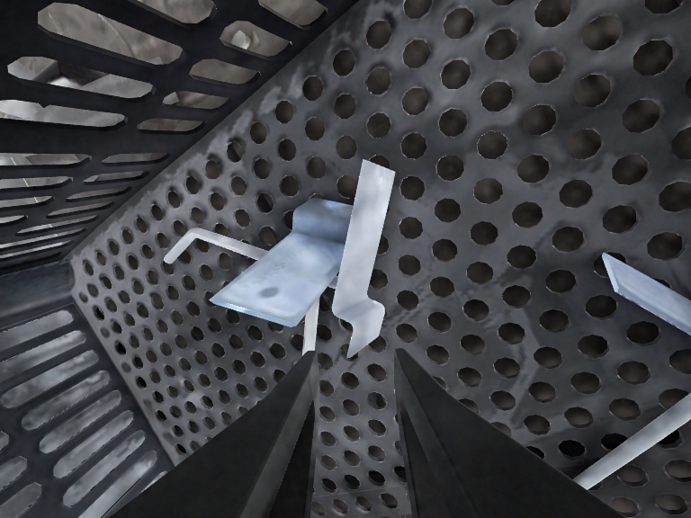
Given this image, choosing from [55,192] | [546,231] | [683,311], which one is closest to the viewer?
[683,311]

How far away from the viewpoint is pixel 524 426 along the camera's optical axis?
136mm

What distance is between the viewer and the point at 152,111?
117 mm

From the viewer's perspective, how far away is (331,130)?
0.132 m

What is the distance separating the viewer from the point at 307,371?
9.0cm

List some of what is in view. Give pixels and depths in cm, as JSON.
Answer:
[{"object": "black plastic crate", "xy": [276, 75], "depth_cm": 13.4}, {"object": "metal bracket", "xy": [371, 200], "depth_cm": 11.2}]

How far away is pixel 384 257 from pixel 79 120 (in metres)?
0.151

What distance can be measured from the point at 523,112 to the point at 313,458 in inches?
4.66

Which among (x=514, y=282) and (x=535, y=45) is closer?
(x=535, y=45)

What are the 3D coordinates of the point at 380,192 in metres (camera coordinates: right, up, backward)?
(0.012, 0.022, -0.118)

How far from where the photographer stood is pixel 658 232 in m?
0.105

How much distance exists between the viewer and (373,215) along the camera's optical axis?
11.8 cm

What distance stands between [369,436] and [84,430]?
163 mm

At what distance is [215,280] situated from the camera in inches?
6.84

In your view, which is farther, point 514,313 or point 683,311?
point 514,313

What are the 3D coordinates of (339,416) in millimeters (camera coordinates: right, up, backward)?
(-3, -76, -168)

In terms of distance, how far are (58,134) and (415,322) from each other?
0.442ft

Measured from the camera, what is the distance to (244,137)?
0.479 feet
